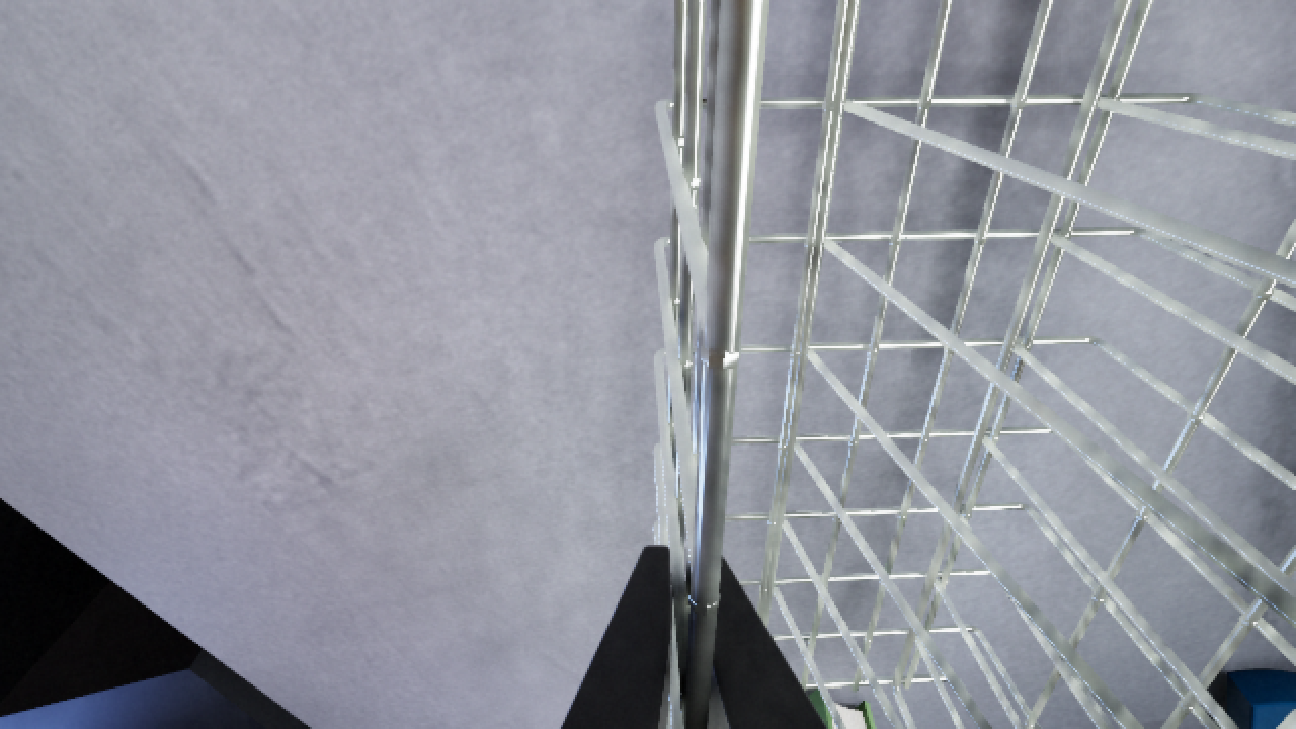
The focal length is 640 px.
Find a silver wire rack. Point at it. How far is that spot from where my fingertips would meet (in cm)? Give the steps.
Where the fingertips would meet: pixel (674, 566), depth ≈ 10.4 cm
Silver wire rack: pixel (707, 458), depth ≈ 5.4 cm
Forward = object depth - fingertip depth = 5.4 - 10.4 = -5.0 cm
Right of the fingertips ≈ 0.1 cm
Down from the fingertips ≈ -2.5 cm
Distance = √(forward² + right² + down²) = √((-5.0)² + 0.1² + (-2.5)²) = 5.6 cm
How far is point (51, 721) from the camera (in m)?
0.33
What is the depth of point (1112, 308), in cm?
18.0
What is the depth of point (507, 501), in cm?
22.9
